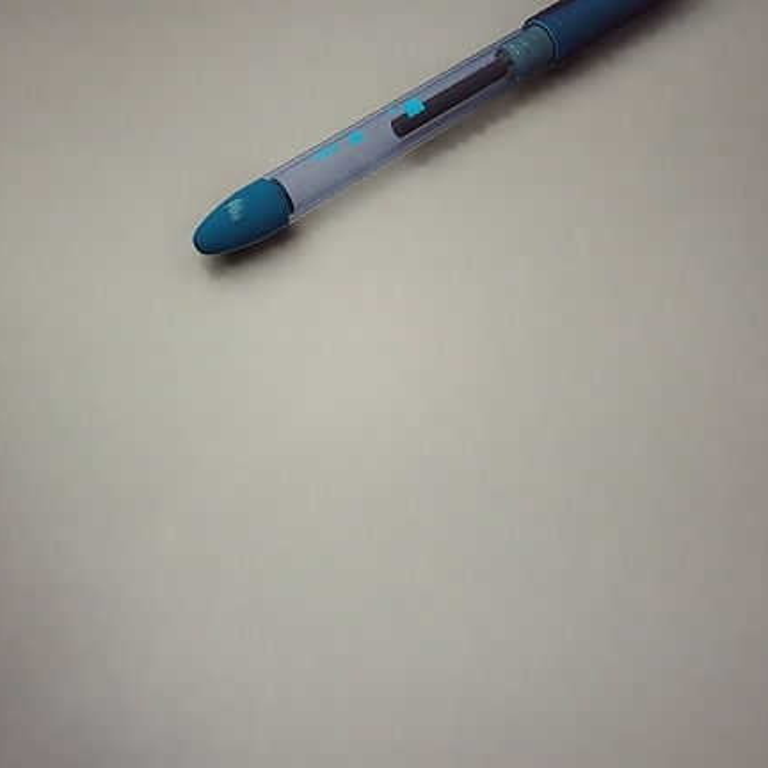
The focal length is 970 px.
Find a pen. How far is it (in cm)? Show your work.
Location: (256, 223)
Edge pixels: (360, 119), (387, 163)
Size in pixels = √((387 - 360)² + (163 - 119)²) = 52 px
Actual size ≈ 1.0 cm
Distance = focal length · actual size / size in pixels = 970 · 1.0 / 52 = 18.7 cm
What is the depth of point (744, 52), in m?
0.207
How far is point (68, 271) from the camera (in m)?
0.194
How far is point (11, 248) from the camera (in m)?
0.202
